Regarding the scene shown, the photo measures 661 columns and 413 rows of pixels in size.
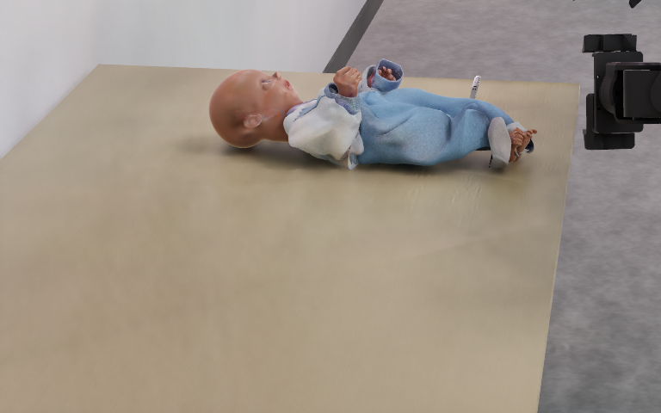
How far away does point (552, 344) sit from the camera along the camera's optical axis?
494.3cm

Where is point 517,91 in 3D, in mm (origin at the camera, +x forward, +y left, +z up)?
(3905, -300, 184)

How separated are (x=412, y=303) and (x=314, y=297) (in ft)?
0.392

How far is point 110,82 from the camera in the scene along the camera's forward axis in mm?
3945

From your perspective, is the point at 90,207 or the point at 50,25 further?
the point at 50,25

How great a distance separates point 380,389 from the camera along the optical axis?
2654mm

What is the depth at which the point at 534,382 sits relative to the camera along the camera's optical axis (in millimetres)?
2677

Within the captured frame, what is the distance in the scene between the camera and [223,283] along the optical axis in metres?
2.989

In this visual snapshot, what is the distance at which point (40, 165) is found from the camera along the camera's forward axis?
3.479m

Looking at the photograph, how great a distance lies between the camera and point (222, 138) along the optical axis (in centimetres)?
354.4

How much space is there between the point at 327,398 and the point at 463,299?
365mm

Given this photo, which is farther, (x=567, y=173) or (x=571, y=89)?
(x=571, y=89)

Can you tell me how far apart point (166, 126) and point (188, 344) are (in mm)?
948

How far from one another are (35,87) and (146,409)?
122.8 cm

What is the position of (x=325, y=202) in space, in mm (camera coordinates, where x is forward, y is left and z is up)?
(3316, 6, 5)

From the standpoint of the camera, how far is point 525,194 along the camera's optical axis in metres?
3.358

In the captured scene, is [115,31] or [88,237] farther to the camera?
[115,31]
